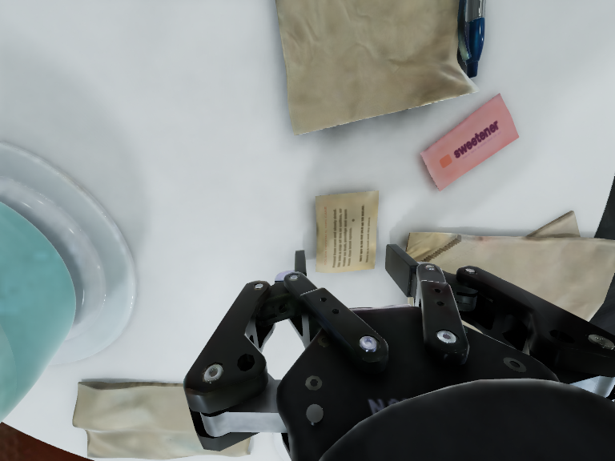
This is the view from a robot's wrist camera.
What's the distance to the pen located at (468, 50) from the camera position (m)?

Roughly 0.130 m from the viewpoint.

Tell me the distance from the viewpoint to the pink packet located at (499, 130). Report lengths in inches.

5.9 in or so.

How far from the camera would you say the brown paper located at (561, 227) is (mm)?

Maybe 171 mm.

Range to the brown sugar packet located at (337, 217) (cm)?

The camera is 15.8 cm from the brown sugar packet located at (337, 217).

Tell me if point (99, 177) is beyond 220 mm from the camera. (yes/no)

No

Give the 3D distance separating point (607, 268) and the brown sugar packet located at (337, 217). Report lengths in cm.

That's roughly 22.4 cm.

